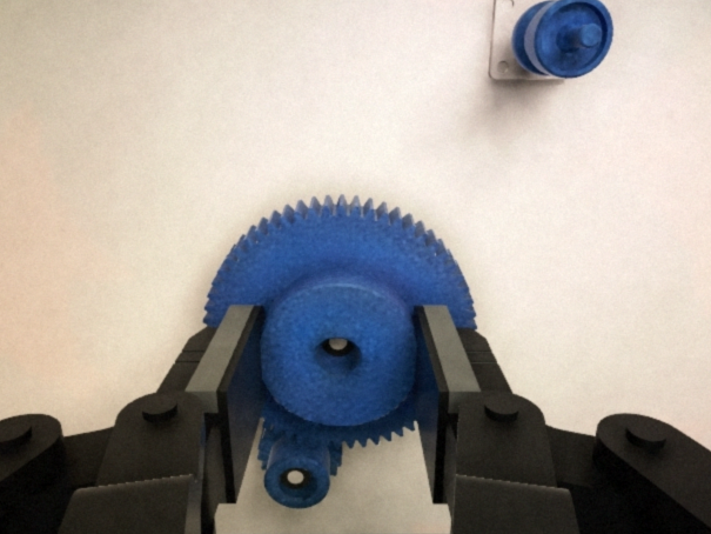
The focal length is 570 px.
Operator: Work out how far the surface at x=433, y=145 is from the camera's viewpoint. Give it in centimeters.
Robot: 13.1
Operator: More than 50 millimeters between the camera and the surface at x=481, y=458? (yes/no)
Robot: Yes
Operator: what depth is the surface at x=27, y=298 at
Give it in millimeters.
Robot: 145
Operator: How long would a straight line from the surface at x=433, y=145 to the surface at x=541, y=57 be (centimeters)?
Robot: 3.5
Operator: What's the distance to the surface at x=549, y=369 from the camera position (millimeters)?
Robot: 153
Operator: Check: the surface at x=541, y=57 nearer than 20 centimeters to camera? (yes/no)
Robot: Yes
